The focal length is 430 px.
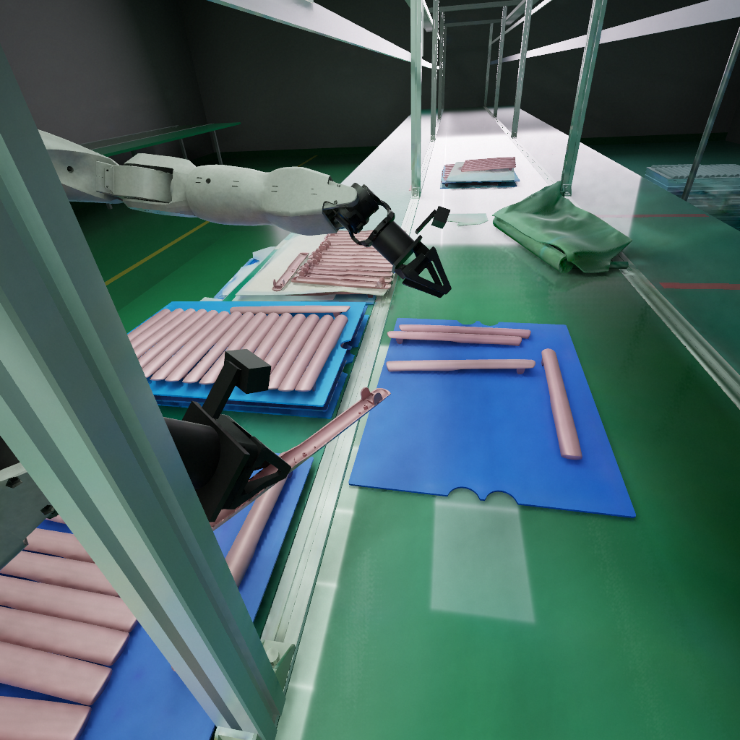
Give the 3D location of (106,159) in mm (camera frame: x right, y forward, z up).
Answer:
(-499, 806, 399)

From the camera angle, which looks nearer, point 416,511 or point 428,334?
point 416,511

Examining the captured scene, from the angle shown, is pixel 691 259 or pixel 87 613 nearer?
pixel 87 613

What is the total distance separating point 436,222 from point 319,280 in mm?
450

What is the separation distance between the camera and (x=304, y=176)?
0.73 m

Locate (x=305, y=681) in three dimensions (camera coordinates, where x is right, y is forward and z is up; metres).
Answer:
(-0.061, 0.404, -0.296)

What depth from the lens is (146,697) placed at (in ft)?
1.23

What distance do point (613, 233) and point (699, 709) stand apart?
1.21 metres

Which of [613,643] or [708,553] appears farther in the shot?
[708,553]

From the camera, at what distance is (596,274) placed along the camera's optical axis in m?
1.14

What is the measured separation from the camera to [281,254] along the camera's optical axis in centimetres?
133.8

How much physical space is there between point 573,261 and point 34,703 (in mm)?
1263

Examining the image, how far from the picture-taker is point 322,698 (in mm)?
392

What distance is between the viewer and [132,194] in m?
0.81

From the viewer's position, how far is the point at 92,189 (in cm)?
79.1

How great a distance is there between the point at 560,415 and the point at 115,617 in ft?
2.04

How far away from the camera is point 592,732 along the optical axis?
1.187 feet
